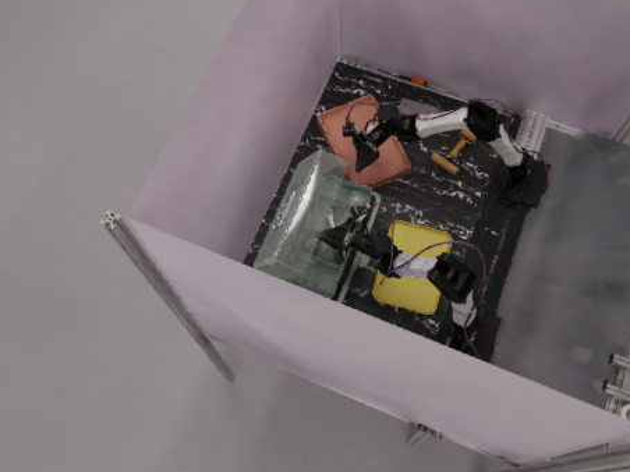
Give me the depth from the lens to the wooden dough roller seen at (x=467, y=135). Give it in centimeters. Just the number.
254
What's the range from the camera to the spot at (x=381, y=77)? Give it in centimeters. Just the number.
268
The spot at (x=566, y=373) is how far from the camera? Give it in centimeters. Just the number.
224
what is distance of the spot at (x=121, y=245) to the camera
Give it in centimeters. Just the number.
151
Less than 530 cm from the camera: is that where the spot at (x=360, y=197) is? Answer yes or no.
Yes.
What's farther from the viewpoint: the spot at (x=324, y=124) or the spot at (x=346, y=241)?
spot at (x=324, y=124)
